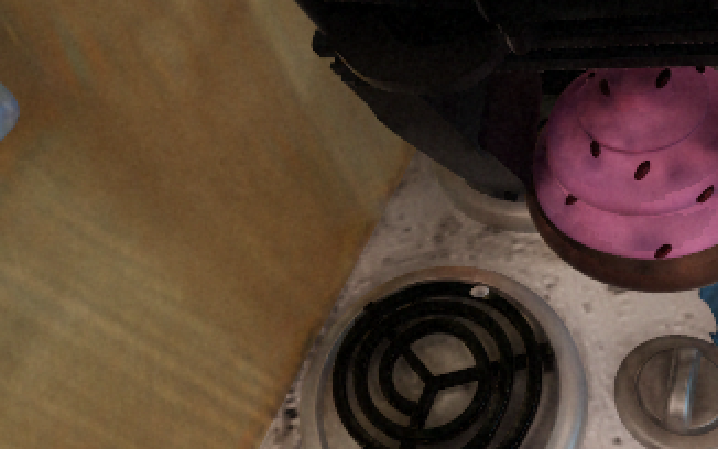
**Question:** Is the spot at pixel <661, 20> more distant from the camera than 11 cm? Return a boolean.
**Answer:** False

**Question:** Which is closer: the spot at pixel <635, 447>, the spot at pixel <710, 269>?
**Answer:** The spot at pixel <710, 269>

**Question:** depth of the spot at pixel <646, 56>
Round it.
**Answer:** 9 cm

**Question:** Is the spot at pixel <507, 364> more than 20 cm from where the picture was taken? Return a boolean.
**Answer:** True

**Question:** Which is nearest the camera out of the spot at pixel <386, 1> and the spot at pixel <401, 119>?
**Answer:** The spot at pixel <386, 1>

